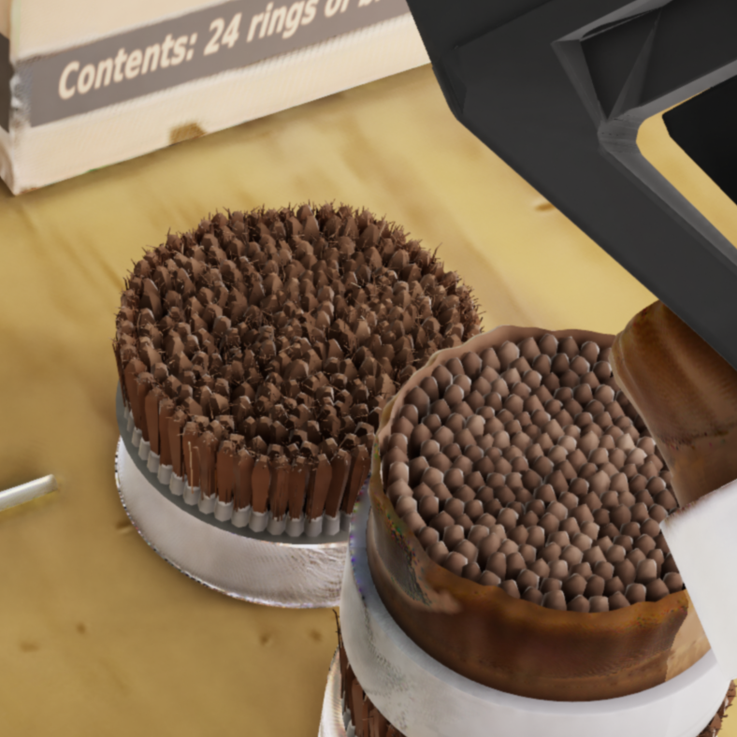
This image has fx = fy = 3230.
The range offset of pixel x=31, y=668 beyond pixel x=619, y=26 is 12.8 inches.
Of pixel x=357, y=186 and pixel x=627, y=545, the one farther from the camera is pixel x=357, y=186.
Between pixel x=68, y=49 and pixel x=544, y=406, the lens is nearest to pixel x=544, y=406.
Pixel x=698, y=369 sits 16.3 inches from the camera.
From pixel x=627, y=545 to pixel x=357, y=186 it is 8.9 inches.
